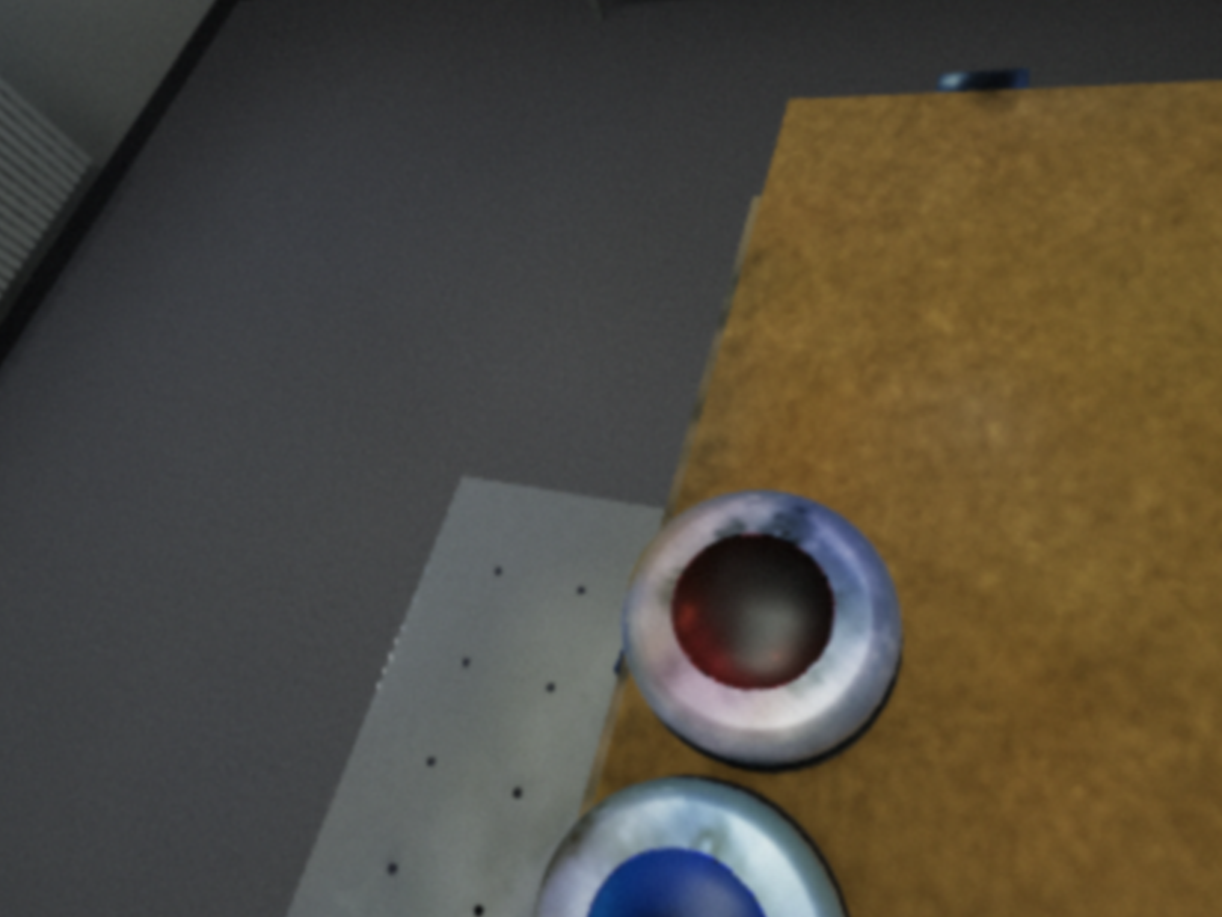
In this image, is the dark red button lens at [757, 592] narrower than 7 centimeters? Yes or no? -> Yes
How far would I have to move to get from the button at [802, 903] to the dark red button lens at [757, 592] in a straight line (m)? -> 0.065
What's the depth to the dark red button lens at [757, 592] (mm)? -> 163
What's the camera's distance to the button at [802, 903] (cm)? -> 13.9
